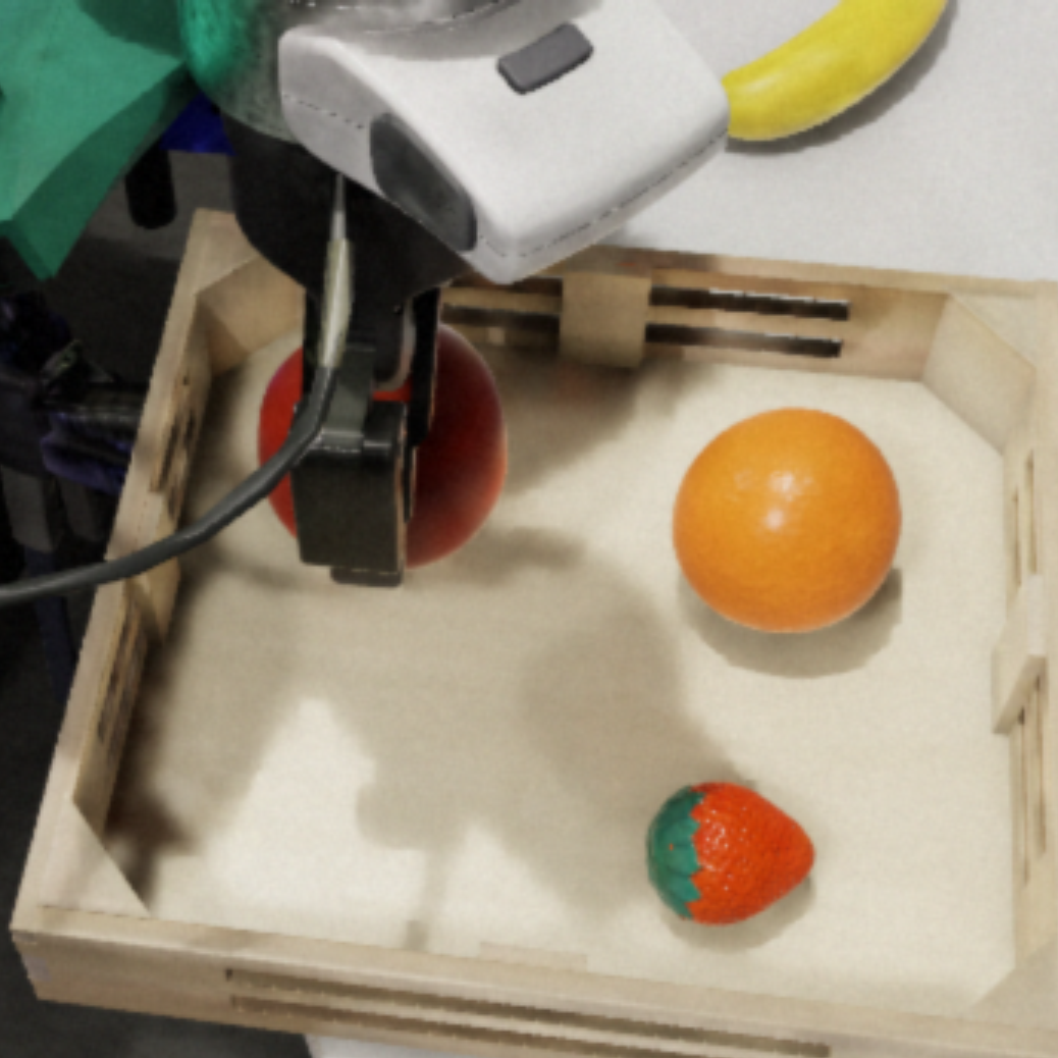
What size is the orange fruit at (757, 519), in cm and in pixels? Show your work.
True size ≈ 7.1 cm
Edges: (672, 519), (902, 519)
Size in pixels = 902 - 672 = 230 px
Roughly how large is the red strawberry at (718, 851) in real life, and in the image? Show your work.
True size ≈ 4.3 cm
Edges: (666, 799), (771, 904)
Size in pixels = √((771 - 666)² + (904 - 799)²) = 148 px
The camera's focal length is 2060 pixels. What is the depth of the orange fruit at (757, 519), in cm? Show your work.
Distance = focal length × true size / size in pixels = 2060 × 7.1 / 230 = 63.6 cm
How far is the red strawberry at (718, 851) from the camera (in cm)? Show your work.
Distance = focal length × true size / size in pixels = 2060 × 4.3 / 148 = 59.9 cm
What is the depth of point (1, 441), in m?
0.837
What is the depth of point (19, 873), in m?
1.484
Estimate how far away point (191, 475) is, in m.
0.732
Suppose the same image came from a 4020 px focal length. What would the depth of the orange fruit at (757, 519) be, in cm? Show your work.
Distance = focal length × true size / size in pixels = 4020 × 7.1 / 230 = 124.1 cm
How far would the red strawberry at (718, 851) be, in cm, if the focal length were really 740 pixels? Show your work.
Distance = focal length × true size / size in pixels = 740 × 4.3 / 148 = 21.5 cm
